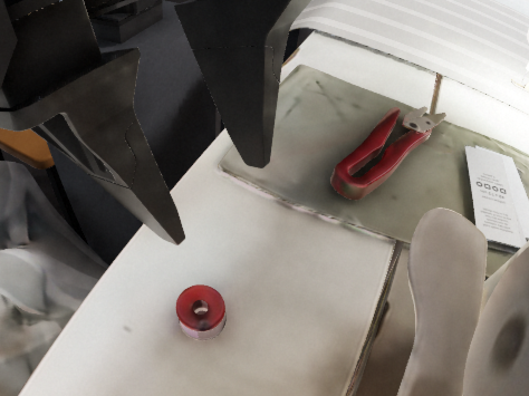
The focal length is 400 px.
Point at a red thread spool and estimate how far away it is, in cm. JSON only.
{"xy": [210, 300], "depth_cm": 15.8}
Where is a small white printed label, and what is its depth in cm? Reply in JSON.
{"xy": [488, 168], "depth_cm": 23.9}
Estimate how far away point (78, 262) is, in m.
0.40
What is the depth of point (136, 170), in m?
0.10
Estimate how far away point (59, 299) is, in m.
0.33
